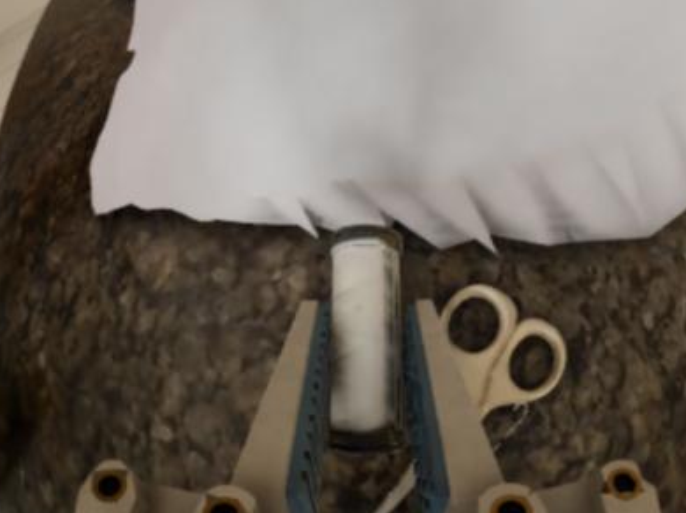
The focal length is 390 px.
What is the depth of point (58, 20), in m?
0.252
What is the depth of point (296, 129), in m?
0.130
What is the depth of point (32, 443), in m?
0.116
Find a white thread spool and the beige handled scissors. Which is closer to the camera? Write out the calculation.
White thread spool: at (354, 401), depth ≈ 8.5 cm
Beige handled scissors: at (484, 385), depth ≈ 13.2 cm
Comparison: 8.5 < 13.2
Closer: white thread spool
